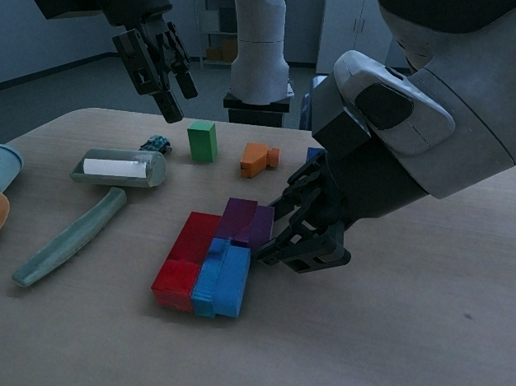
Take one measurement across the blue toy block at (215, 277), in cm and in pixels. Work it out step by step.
Actual span ≈ 4.5 cm
Opposite edges: (199, 274), (245, 284)
Span in pixels = √((245 - 199)² + (284 - 274)²) = 47 px
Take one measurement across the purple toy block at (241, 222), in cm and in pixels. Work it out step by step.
Actual span ≈ 6.0 cm
Opposite edges: (222, 215), (271, 234)
Span in pixels = √((271 - 222)² + (234 - 215)²) = 53 px
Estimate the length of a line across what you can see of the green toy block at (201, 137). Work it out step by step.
Actual span ≈ 6.9 cm
Opposite edges: (200, 121), (204, 161)
Span in pixels = √((204 - 200)² + (161 - 121)²) = 40 px
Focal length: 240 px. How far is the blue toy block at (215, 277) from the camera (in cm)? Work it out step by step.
Distance = focal length · actual span / span in pixels = 240 · 4.5 / 47 = 23.0 cm
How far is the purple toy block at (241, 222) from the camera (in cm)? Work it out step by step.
Distance = focal length · actual span / span in pixels = 240 · 6.0 / 53 = 27.2 cm
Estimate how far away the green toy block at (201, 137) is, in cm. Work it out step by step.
Distance = focal length · actual span / span in pixels = 240 · 6.9 / 40 = 41.4 cm
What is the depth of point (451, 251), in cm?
28.5
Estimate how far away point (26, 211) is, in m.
0.329
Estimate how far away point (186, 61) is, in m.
0.360
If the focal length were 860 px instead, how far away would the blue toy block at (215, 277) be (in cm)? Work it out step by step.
Distance = focal length · actual span / span in pixels = 860 · 4.5 / 47 = 82.3 cm
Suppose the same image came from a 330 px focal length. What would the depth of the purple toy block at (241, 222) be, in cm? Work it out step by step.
Distance = focal length · actual span / span in pixels = 330 · 6.0 / 53 = 37.4 cm
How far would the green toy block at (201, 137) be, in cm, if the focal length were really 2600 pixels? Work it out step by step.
Distance = focal length · actual span / span in pixels = 2600 · 6.9 / 40 = 448.5 cm
